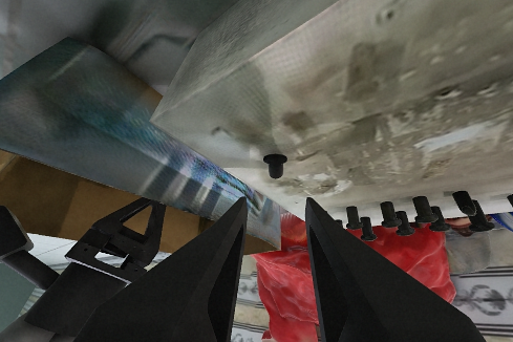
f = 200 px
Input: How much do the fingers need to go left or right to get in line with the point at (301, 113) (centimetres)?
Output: Probably 1.2 centimetres right.
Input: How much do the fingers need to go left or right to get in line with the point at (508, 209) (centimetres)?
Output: Probably 20.2 centimetres right.
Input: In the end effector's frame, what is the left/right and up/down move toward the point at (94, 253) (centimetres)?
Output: It's 15.8 centimetres left and 7.9 centimetres down in the gripper's frame.
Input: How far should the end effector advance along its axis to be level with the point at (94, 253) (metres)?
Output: Something like 0.020 metres.
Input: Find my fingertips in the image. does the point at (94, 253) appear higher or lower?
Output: In the image, the point at (94, 253) appears lower than the fingertips.
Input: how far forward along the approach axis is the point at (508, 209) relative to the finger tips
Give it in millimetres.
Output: That'd be 46 millimetres.
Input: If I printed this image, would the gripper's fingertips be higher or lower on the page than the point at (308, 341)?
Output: The gripper's fingertips are higher in the image.
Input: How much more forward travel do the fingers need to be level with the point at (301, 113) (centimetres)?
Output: Around 0.8 centimetres to go.
